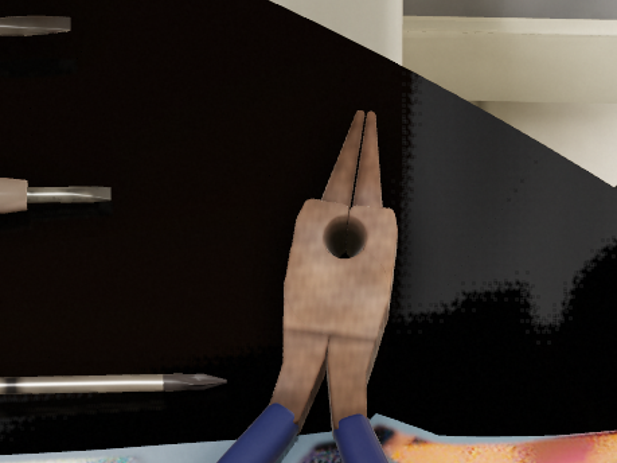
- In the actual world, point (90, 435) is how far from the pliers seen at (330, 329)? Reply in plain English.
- Measured in 3D, the distance from point (90, 435) to the pliers seen at (330, 329) is 0.045 m.
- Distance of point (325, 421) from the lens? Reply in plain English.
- From the viewpoint of this photo, point (325, 421) is 0.428 m away.
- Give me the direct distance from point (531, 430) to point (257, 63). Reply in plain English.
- The distance separating point (531, 430) and point (257, 63) is roughly 0.089 m.
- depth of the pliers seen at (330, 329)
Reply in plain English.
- The pliers seen at (330, 329) is at a depth of 0.424 m.
